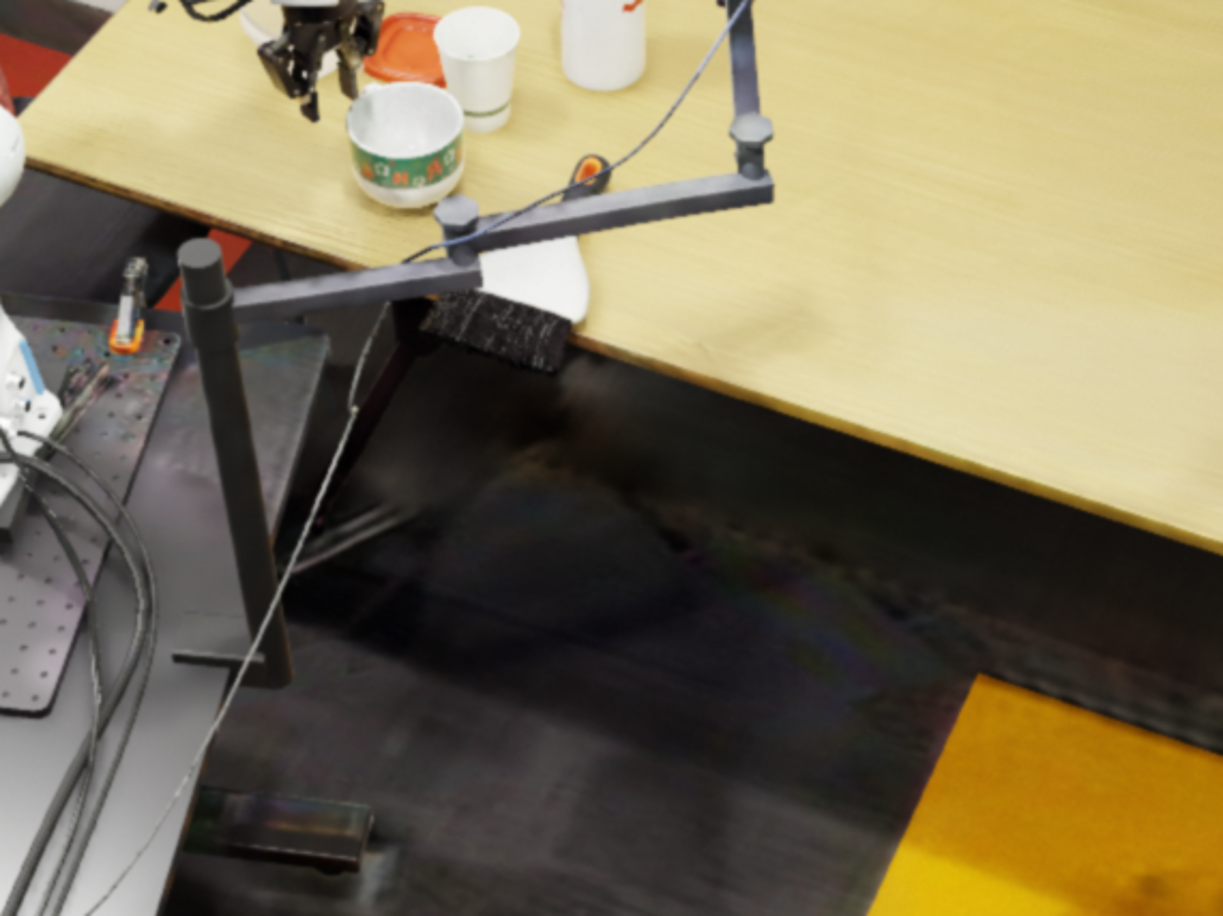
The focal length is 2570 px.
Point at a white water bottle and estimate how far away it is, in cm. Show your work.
Pixel: (616, 16)
Endpoints: (560, 9), (645, 9)
Size in the image = 645 - 560 = 85 px
Real size: about 9.1 cm
Distance from the camera = focal length * real size / size in the image = 2570 * 9.1 / 85 = 275.1 cm
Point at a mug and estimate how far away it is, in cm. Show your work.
Pixel: (389, 155)
Endpoints: (404, 81), (404, 208)
Size in the image = 208 - 81 = 127 px
Real size: about 13.8 cm
Distance from the camera = focal length * real size / size in the image = 2570 * 13.8 / 127 = 279.3 cm
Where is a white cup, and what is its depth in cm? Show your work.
Pixel: (483, 95)
Endpoints: (470, 8), (500, 126)
Size in the image = sqrt((500 - 470)^2 + (126 - 8)^2) = 122 px
Real size: about 12.6 cm
Distance from the camera = focal length * real size / size in the image = 2570 * 12.6 / 122 = 265.4 cm
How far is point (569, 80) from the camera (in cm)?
280.7
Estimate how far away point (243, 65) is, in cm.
281.4
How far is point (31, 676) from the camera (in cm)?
218.5
